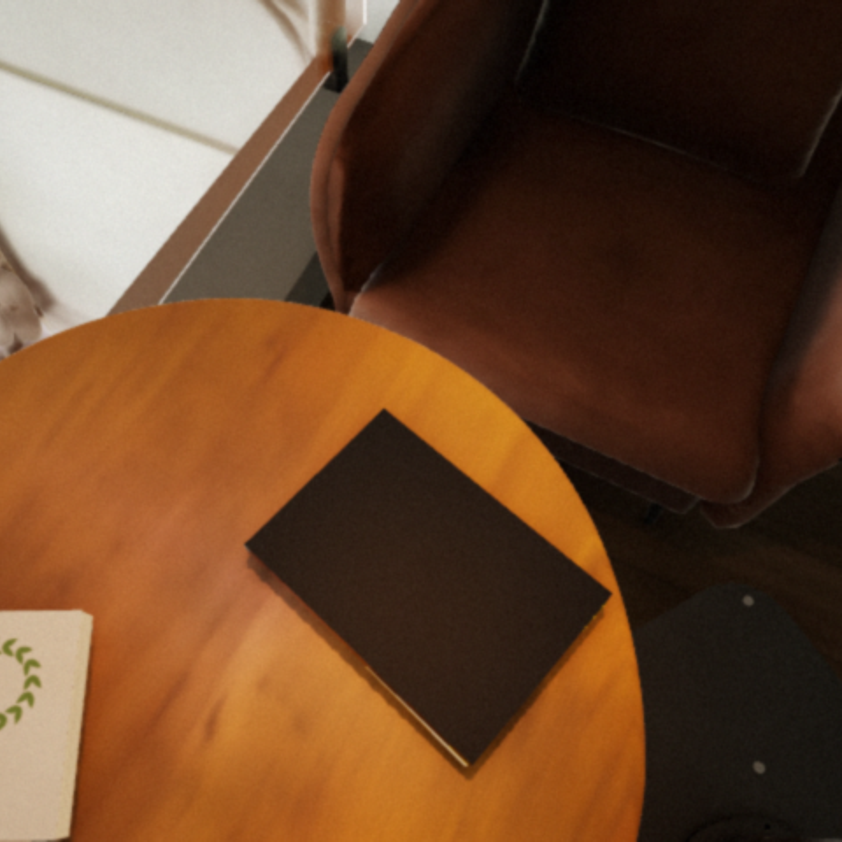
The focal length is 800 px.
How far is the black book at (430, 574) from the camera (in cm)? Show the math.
Physical span ~ 23.4 cm
Edges: (321, 468), (541, 681)
Span in pixels = sqrt((541 - 321)**2 + (681 - 468)**2) = 306 px
Depth = focal length * physical span / span in pixels = 800 * 23.4 / 306 = 61.2 cm
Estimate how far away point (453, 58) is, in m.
1.16
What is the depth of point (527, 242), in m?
1.20
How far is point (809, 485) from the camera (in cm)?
145.0
